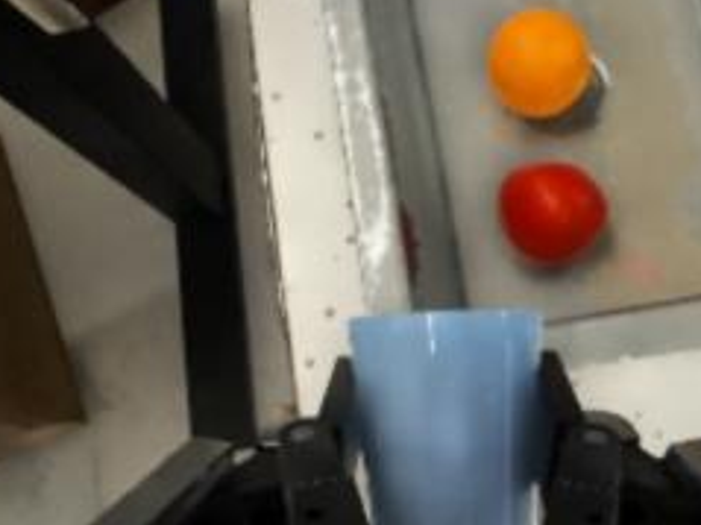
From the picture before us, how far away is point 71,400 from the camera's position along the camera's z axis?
0.80 m

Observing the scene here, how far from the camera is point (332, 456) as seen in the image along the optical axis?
4.94 inches

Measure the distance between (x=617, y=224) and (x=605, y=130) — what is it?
0.04 metres

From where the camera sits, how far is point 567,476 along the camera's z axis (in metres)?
0.12

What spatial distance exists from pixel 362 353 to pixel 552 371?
0.149ft

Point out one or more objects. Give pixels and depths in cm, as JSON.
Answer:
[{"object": "orange fruit", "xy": [552, 80], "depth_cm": 26.3}, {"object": "red toy tomato", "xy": [549, 215], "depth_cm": 24.8}]

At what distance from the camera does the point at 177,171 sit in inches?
26.47

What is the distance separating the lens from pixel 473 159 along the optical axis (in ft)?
0.97

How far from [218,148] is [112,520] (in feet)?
2.38

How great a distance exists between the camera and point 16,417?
0.68m

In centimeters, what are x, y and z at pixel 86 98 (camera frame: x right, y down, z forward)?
(-18.5, -11.7, 52.1)

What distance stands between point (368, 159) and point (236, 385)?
1.802ft

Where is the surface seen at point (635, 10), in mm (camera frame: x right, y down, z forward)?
(131, -115, 301)

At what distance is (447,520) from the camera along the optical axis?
14.3 centimetres

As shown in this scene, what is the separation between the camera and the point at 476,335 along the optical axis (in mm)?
145
